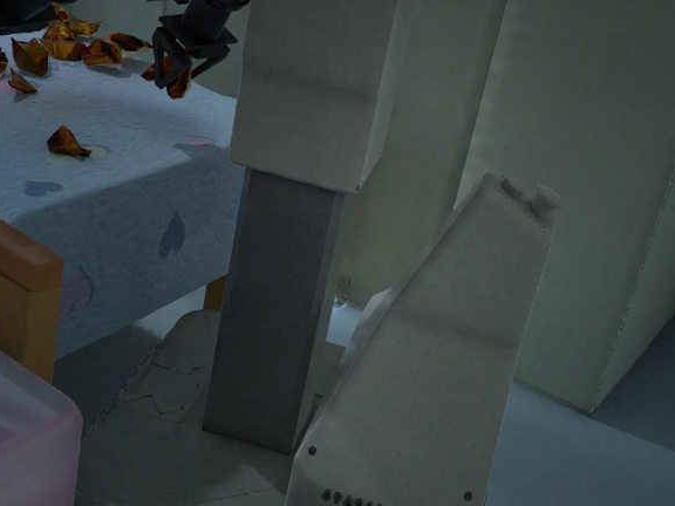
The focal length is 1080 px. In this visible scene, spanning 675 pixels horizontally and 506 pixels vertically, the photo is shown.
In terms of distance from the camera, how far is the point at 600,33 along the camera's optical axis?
189.9cm

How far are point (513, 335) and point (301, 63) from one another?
411 mm

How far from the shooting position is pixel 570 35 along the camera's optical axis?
192.9cm

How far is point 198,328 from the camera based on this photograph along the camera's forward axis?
165.0cm

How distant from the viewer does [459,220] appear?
4.094 feet

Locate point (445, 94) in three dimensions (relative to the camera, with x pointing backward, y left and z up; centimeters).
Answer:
(-209.1, -21.1, 30.9)

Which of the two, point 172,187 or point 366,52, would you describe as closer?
point 366,52

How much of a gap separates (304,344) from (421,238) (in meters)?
0.910

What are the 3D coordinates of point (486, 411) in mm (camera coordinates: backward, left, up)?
(-1245, -173, -184)

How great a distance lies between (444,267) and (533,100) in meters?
0.823

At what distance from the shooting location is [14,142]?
1439mm

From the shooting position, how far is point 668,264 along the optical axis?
224.9 cm

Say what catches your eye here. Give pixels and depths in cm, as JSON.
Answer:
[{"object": "folded orange-brown paper", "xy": [130, 41], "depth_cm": 181.4}]

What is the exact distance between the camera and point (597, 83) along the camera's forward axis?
6.322 feet

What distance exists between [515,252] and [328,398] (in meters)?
0.281

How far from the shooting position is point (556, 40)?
6.383 feet

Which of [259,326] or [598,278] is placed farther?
[598,278]

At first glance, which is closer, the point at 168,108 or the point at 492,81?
the point at 168,108
